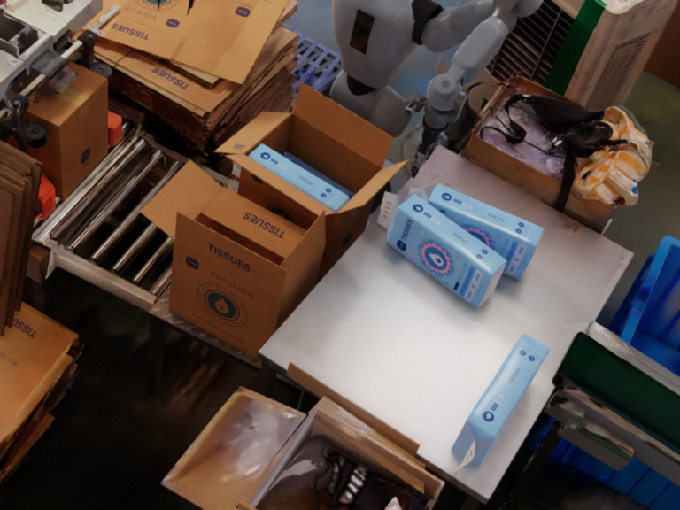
Camera-to-pixel [185, 56] range, in metres? Number only.
Answer:
3.57
Please tell me the depth of the open cardboard box near [598, 212] as seen from the camera. (in metres) Number only.
Answer:
3.25
Please tell me the depth of the brown cardboard box near [223, 245] as seen from the camera. (in metres) Number only.
Answer:
2.85
Estimate the camera's range to the black accessory near [591, 139]. (in metres) Number only.
Answer:
3.27
what is distance of pixel [69, 179] to the camera
(in metres) Number only.
Answer:
3.34
What's the distance to pixel [331, 93] from the camera position, in metres? Number only.
Answer:
3.48
